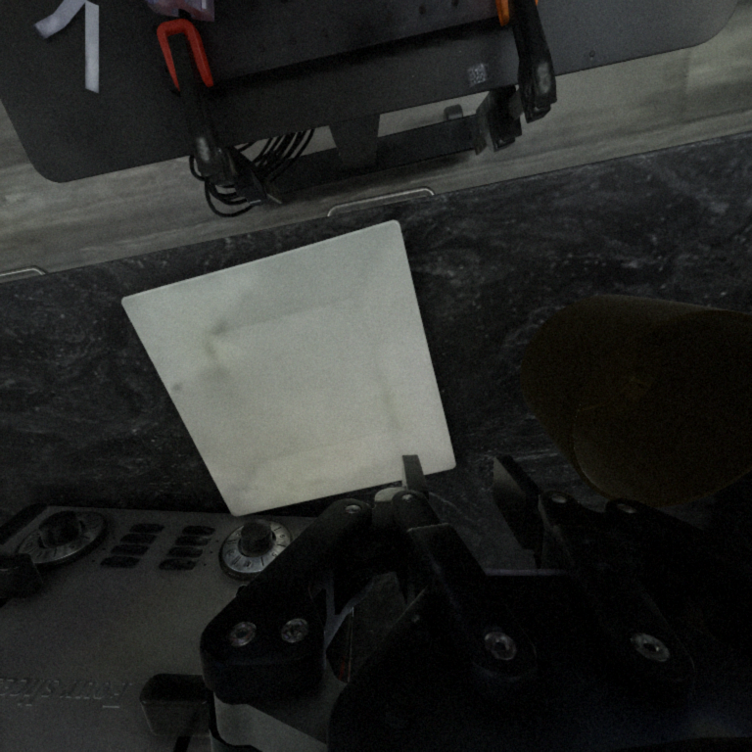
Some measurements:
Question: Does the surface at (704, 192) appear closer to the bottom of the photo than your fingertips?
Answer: No.

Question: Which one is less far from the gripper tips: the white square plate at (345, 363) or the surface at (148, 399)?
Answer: The white square plate.

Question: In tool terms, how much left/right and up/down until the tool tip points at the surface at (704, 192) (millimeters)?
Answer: Right by 164 mm, up by 146 mm.

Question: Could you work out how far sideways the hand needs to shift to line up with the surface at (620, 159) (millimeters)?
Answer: Right by 108 mm.

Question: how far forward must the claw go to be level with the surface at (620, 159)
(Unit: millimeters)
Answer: 81 mm.

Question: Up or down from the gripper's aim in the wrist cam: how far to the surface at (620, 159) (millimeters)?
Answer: Up by 164 mm.

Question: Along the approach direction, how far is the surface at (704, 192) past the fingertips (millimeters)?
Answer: 85 mm.

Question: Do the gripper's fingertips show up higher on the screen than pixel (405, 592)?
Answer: Yes.

